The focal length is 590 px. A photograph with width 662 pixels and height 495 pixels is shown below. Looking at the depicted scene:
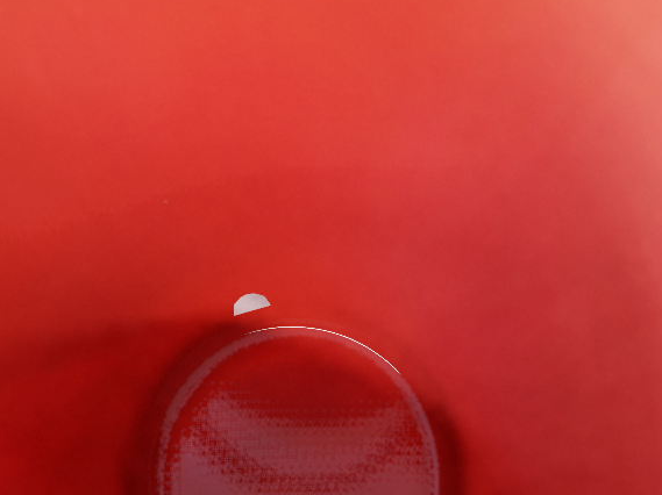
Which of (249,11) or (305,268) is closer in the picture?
(249,11)

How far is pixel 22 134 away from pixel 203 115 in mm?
22

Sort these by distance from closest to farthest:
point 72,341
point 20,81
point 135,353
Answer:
point 20,81
point 72,341
point 135,353

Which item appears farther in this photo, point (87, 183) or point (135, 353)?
point (135, 353)

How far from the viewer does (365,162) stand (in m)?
0.085

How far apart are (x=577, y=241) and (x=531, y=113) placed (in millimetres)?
16

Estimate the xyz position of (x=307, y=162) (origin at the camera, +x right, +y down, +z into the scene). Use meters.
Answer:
(-0.003, -0.013, 0.088)

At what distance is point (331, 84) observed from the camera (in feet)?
0.242

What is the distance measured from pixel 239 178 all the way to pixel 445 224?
0.105 ft

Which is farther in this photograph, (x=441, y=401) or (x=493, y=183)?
(x=441, y=401)

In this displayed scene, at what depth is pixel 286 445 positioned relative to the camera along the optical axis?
12.8cm

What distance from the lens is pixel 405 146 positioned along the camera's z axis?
8.0 centimetres

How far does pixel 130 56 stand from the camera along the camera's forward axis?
66 millimetres

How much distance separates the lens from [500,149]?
70 mm

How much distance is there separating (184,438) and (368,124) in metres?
0.085

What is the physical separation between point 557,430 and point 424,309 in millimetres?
37

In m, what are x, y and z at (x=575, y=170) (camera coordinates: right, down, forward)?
(0.026, -0.008, 0.063)

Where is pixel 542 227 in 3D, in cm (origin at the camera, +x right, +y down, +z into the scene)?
(2.6, -0.2, 7.2)

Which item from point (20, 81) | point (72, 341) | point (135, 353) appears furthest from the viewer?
point (135, 353)

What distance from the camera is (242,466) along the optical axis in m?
0.126

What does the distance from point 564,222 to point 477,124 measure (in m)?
0.015

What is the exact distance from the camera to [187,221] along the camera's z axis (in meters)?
0.096

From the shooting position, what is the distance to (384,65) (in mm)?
69
